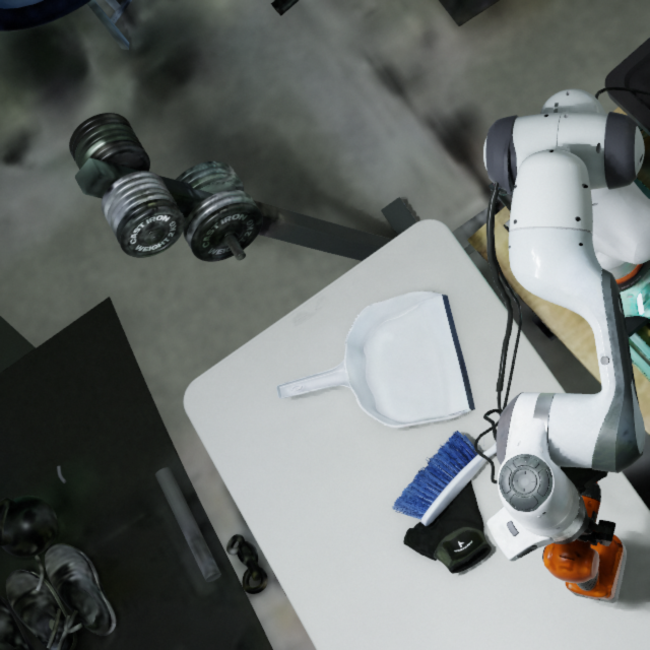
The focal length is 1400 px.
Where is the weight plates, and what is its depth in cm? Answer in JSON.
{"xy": [220, 228], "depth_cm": 280.8}
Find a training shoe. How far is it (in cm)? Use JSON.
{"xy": [59, 562], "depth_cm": 358.0}
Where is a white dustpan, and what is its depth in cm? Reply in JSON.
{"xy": [397, 340], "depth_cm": 256.4}
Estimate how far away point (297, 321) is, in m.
2.652
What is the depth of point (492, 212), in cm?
194.6
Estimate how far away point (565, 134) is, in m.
1.891
